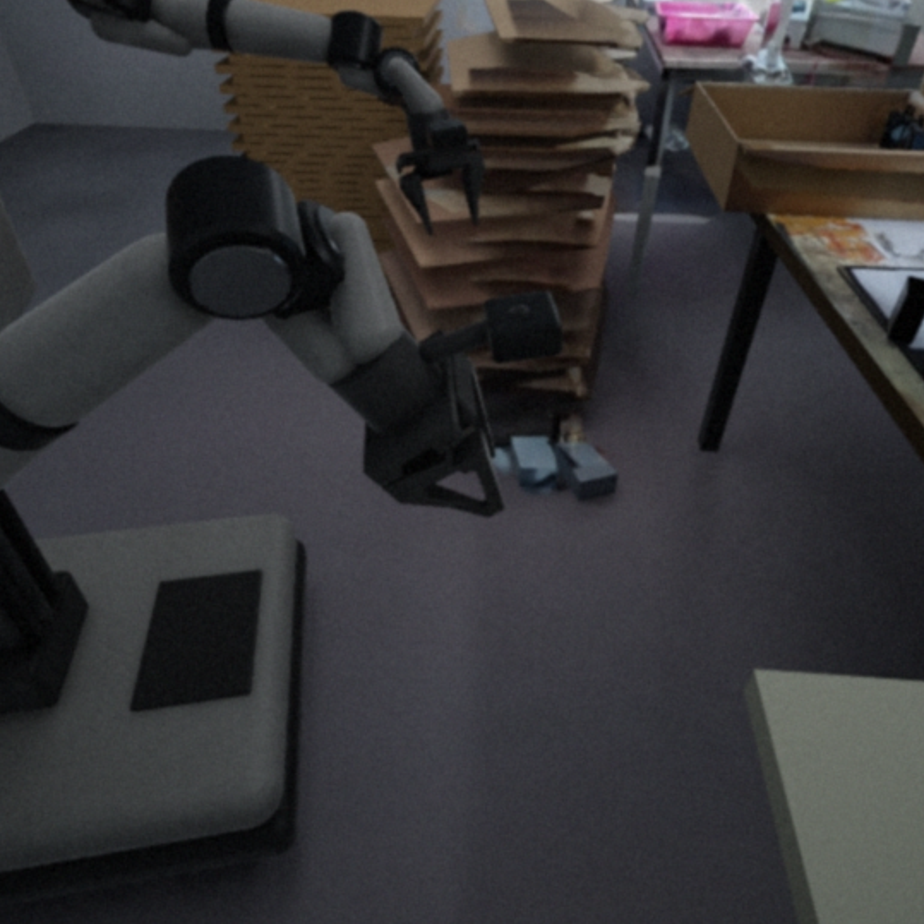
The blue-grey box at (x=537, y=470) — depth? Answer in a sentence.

Relative to the camera, the blue-grey box at (x=537, y=470) sits at a depth of 57.4 inches.

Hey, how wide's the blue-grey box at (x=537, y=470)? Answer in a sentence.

The breadth of the blue-grey box at (x=537, y=470) is about 4.1 inches.

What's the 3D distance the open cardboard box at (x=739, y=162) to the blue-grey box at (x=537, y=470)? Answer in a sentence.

The 3D distance between the open cardboard box at (x=739, y=162) and the blue-grey box at (x=537, y=470) comes to 30.1 inches.

